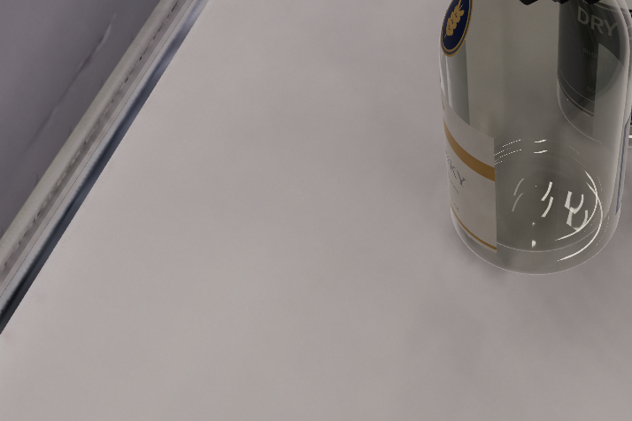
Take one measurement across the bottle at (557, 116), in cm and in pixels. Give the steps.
True size ≈ 8.7 cm
Opposite edges: (441, 106), (630, 123)
Size in the image = √((630 − 441)² + (123 − 106)²) = 190 px
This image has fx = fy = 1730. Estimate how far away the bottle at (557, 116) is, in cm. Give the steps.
Distance from the camera = focal length × true size ÷ size in the image = 1730 × 8.7 ÷ 190 = 79.2 cm
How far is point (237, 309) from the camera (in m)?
0.85
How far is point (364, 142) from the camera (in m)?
0.93
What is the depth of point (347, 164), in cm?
91.8
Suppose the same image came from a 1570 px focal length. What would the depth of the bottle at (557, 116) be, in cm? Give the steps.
Distance from the camera = focal length × true size ÷ size in the image = 1570 × 8.7 ÷ 190 = 71.9 cm
